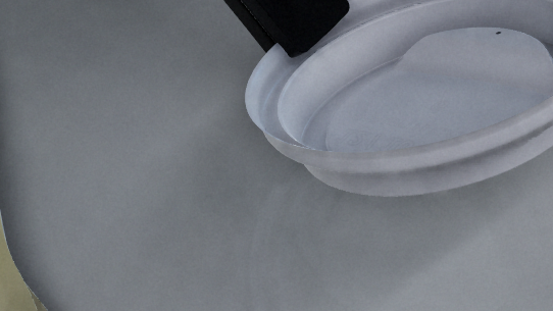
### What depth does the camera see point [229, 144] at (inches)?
16.5 inches

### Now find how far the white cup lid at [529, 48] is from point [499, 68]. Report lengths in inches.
0.4 inches

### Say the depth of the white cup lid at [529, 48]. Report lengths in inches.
14.9 inches

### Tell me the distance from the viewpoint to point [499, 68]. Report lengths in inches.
15.1 inches

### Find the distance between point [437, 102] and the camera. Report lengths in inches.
15.0 inches

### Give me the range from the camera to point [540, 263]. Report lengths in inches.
15.5 inches

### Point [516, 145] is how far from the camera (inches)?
13.6 inches

